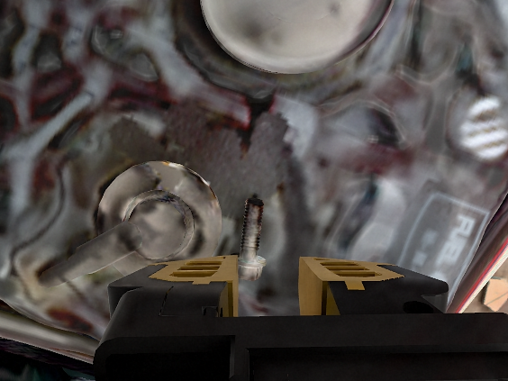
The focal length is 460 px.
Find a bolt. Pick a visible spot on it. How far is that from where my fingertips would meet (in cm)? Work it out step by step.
Where the fingertips would meet: pixel (268, 277), depth: about 16.3 cm
Bolt: pixel (250, 271), depth: about 17.0 cm
Ahead = object depth - fingertip depth = 17.0 - 16.3 = 0.7 cm
Right of the fingertips: about -0.6 cm
Down from the fingertips: about 0.0 cm
Distance = sqrt(ahead^2 + right^2 + down^2) = sqrt(0.7^2 + (-0.6)^2 + 0.0^2) = 0.9 cm
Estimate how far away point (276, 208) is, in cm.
17.8
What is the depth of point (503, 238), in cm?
19.8
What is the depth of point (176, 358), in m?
0.08
